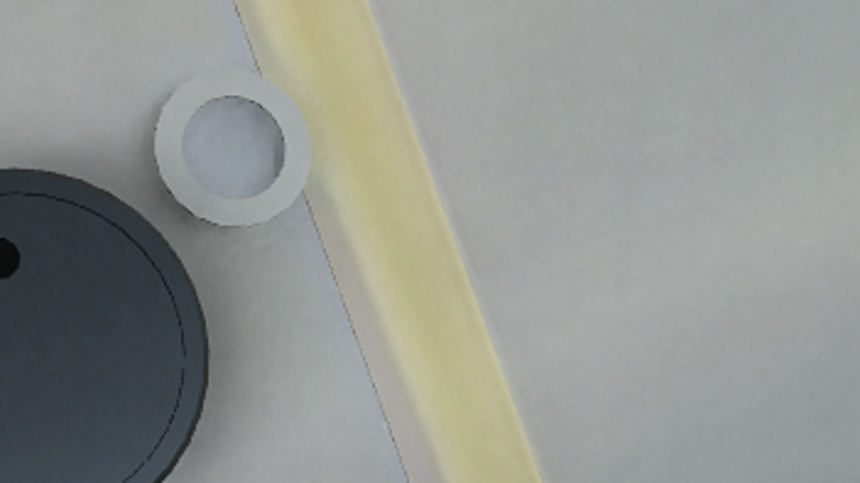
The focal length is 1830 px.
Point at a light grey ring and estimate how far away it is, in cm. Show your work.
Position in the image: (231, 214)
Opposite edges: (232, 68), (232, 228)
Size in pixels = 228 - 68 = 160 px
Physical size ≈ 1.4 cm
Distance = focal length · physical size / size in pixels = 1830 · 1.4 / 160 = 16.0 cm
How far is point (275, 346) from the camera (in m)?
0.161
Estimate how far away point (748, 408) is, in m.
0.172
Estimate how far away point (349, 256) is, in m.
0.163
